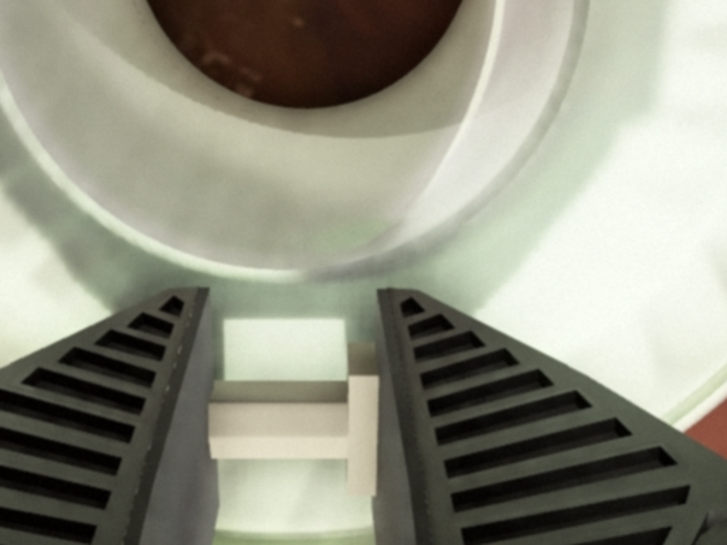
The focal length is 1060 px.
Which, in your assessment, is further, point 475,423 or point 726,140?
point 726,140

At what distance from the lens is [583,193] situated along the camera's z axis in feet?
0.402

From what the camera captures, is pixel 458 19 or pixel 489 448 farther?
pixel 458 19

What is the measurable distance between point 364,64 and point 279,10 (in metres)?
0.019

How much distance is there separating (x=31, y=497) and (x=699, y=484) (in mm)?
48

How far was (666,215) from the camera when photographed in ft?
0.406

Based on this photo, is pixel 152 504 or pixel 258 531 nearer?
pixel 152 504

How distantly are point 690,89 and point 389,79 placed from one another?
0.313 ft

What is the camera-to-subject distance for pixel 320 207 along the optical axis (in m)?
0.148

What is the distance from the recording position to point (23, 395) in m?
0.088

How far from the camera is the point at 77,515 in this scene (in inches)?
2.84

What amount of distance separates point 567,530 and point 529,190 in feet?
0.187

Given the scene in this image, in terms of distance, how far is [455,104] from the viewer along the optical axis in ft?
0.530

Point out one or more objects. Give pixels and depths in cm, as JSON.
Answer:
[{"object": "small beige block", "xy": [308, 433], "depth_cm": 11.0}]

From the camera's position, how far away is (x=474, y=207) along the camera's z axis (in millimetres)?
123

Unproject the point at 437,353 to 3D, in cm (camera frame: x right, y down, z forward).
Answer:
(0.7, 0.8, 10.0)

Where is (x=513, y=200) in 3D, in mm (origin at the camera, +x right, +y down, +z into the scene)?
(17, -8, 122)

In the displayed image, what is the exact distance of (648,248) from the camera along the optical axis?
0.125 meters
